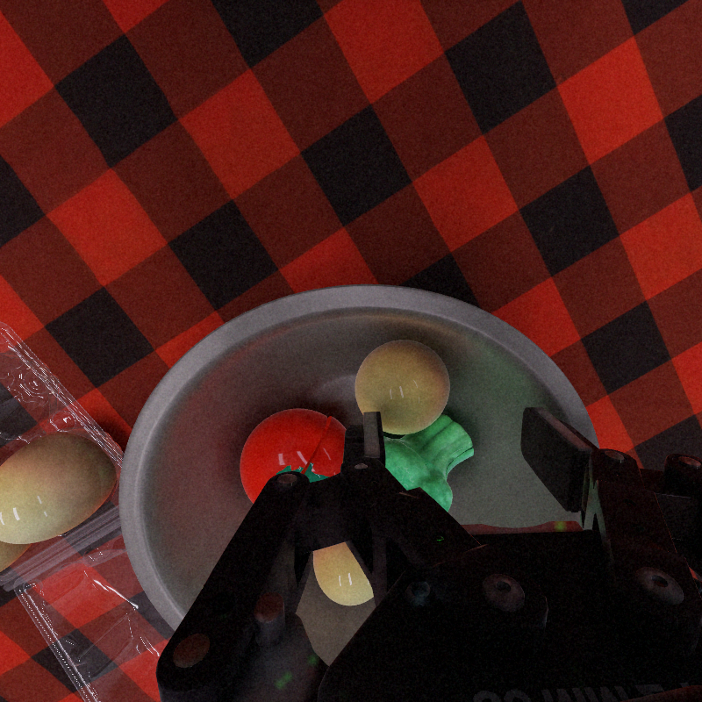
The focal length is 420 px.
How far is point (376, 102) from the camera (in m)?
0.196
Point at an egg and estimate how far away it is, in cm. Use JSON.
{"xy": [21, 501], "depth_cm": 17.3}
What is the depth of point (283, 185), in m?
0.204
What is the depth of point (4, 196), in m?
0.200
